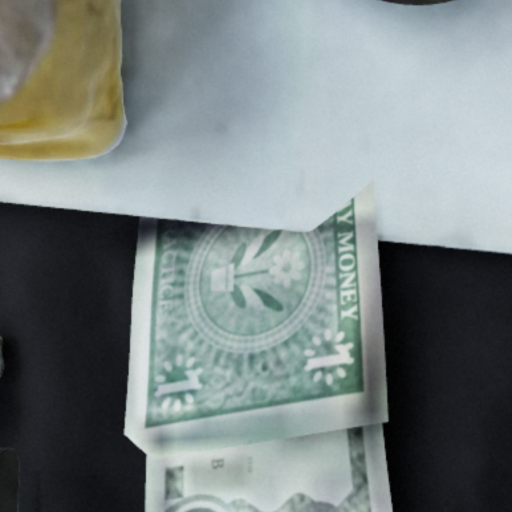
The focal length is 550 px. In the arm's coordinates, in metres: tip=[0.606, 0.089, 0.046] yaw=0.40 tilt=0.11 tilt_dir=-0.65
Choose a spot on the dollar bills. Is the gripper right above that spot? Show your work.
Dollar bills: pixel (281, 419)
Spot straight below the gripper: (277, 380)
Error right in the image ≈ 0.001 m
Error up in the image ≈ -0.010 m
Image right, in the arm's axes = (cos(yaw), sin(yaw)) = (cos(0.40), sin(0.40)) = (0.921, 0.389)
Image up, in the arm's axes = (-sin(yaw), cos(yaw)) = (-0.389, 0.921)
Move = error right · image right + error up · image up = 0.001 · (0.921, 0.389) + (-0.010) · (-0.389, 0.921) = (0.005, -0.009) m
Goal = tip + move = (0.606, 0.089) + (0.005, -0.009) = (0.611, 0.080) m
Length of the move = √(0.005² + (-0.009)²) = 0.010 m
Lined up (within 0.02 m)? 0.010 < 0.02, so yes
